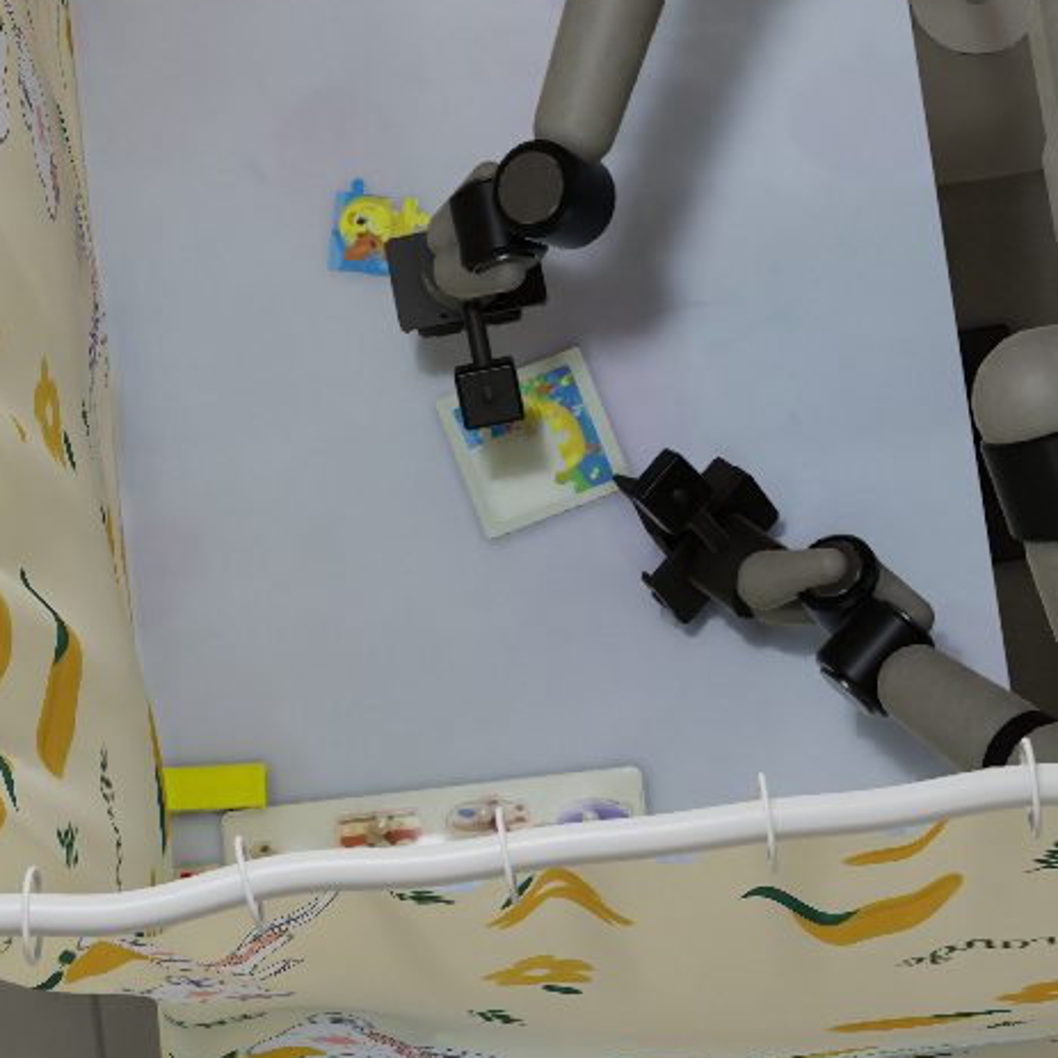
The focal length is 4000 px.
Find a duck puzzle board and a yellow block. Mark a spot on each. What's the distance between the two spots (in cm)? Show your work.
Duck puzzle board: at (506, 476), depth ~ 280.5 cm
Yellow block: at (209, 782), depth ~ 277.2 cm
Difference in the image plane ~ 29.7 cm
Depth difference = 280.5 - 277.2 = 3.3 cm
Straight-line distance = sqrt(difference in the image plane**2 + depth difference**2) = sqrt(29.7**2 + 3.3**2) = 29.9 cm
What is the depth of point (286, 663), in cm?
279.8
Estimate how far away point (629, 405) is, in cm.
280.9
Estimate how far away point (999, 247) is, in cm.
334.8
